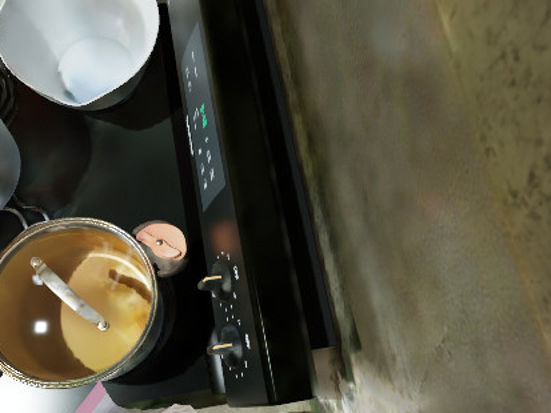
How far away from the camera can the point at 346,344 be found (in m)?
0.557

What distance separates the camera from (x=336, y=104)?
501 mm

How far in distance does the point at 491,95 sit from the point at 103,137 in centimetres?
71.4

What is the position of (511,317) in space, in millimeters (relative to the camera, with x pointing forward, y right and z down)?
(274, 132, 63)

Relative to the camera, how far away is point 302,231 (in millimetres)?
594

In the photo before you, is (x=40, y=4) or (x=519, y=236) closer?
(x=519, y=236)

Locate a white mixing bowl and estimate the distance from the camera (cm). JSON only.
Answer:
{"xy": [88, 51], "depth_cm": 88.7}

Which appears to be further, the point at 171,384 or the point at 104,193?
the point at 104,193

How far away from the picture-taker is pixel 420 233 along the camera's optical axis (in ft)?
1.189

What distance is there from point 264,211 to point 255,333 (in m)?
0.135

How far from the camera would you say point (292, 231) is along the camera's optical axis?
592 mm

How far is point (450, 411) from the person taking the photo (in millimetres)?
348

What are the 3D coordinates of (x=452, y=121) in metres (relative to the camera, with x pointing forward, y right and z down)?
(0.310, 0.110, -0.052)

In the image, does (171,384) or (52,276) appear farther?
(171,384)

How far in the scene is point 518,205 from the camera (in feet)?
0.856

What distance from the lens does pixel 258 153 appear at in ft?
1.830

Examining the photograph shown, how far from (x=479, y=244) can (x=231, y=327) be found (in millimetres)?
315

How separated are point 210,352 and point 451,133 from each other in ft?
1.167
